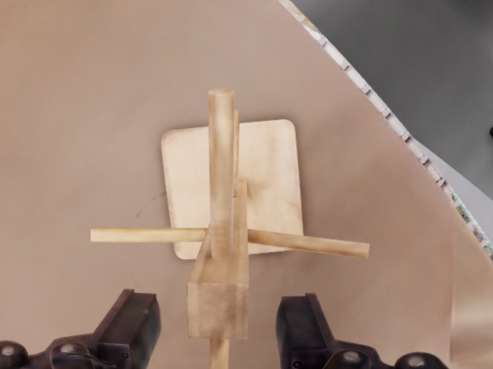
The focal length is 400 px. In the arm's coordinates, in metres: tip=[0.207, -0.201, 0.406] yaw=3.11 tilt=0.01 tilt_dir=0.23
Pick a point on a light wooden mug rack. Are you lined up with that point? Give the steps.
Light wooden mug rack: at (224, 218)
Where the gripper would land: (238, 195)
Error right in the image ≈ 0.002 m
Error up in the image ≈ 0.039 m, ignoring height (the point only appears below the landing spot because of the viewpoint)
Image right, in the arm's axes = (cos(yaw), sin(yaw)) = (cos(3.11), sin(3.11)) = (-1.000, 0.032)
Image up, in the arm's axes = (-sin(yaw), cos(yaw)) = (-0.032, -1.000)
Move = error right · image right + error up · image up = 0.002 · (-1.000, 0.032) + 0.039 · (-0.032, -1.000) = (-0.003, -0.039) m
Target = tip + move = (0.207, -0.201) + (-0.003, -0.039) = (0.204, -0.240) m
Length of the move = √((-0.003)² + (-0.039)²) = 0.039 m
Lined up (within 0.02 m)? 0.039 ≥ 0.02, so no
